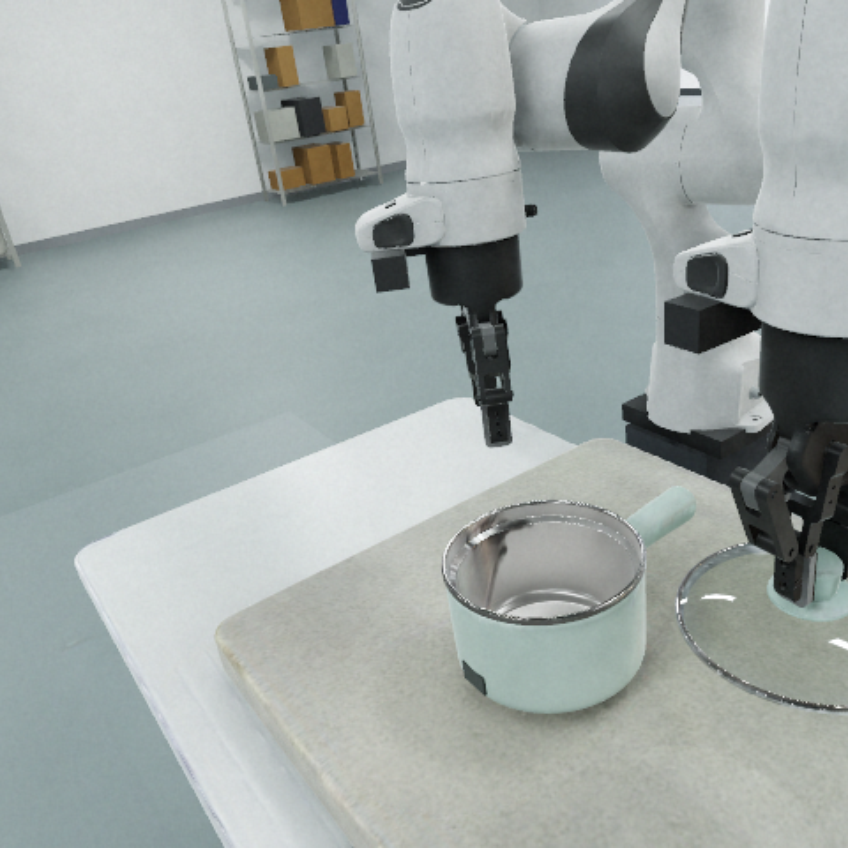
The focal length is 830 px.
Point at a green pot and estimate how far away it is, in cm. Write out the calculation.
Position in the image: (541, 598)
Opposite edges: (565, 500), (585, 708)
Apparent span = √((585 - 565)² + (708 - 500)²) = 209 px
True span ≈ 17.4 cm
Depth = focal length · true span / apparent span = 830 · 17.4 / 209 = 69.1 cm
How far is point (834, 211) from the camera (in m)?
0.366
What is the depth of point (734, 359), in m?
1.034
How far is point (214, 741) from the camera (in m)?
0.708
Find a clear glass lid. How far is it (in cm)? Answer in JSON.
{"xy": [785, 649], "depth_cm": 46.9}
